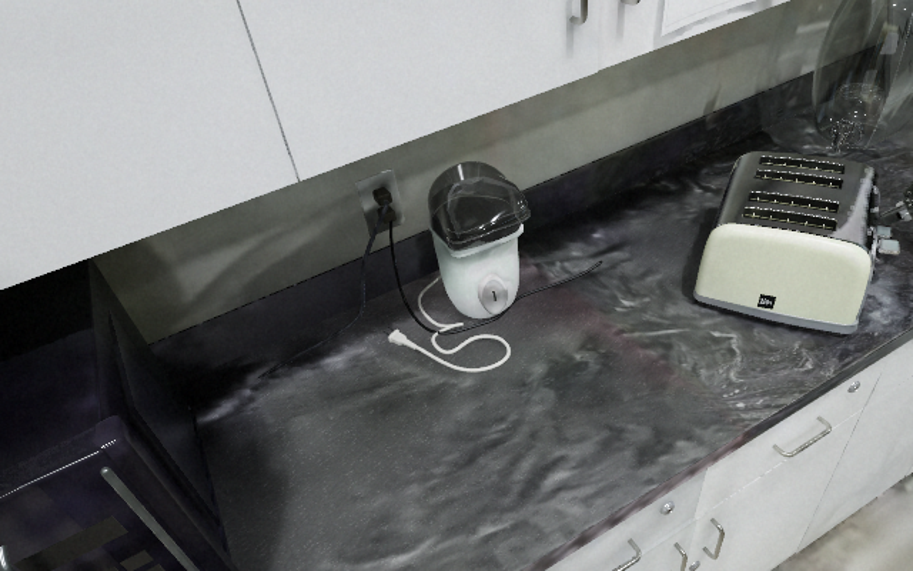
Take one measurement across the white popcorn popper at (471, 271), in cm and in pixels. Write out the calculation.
Physical span ≈ 13.8 cm
Edge pixels: (441, 271), (518, 271)
Span in pixels = 518 - 441 = 77 px
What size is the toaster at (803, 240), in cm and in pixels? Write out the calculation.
Physical span ≈ 30.2 cm
Edge pixels: (783, 322), (825, 157)
Span in pixels = sqrt((825 - 783)^2 + (322 - 157)^2) = 170 px
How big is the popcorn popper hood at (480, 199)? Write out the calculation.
Physical span ≈ 14.8 cm
Edge pixels: (441, 239), (504, 175)
Span in pixels = sqrt((504 - 441)^2 + (239 - 175)^2) = 90 px
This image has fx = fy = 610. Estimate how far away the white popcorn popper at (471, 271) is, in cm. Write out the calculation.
Depth = focal length * physical span / span in pixels = 610 * 13.8 / 77 = 109.3 cm
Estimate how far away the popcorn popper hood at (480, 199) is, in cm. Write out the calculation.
Depth = focal length * physical span / span in pixels = 610 * 14.8 / 90 = 100.3 cm
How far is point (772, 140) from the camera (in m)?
1.46
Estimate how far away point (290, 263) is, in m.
1.08
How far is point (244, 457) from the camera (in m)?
0.96
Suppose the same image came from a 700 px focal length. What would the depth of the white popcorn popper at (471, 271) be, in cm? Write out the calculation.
Depth = focal length * physical span / span in pixels = 700 * 13.8 / 77 = 125.5 cm
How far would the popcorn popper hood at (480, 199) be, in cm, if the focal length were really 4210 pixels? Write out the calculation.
Depth = focal length * physical span / span in pixels = 4210 * 14.8 / 90 = 692.3 cm
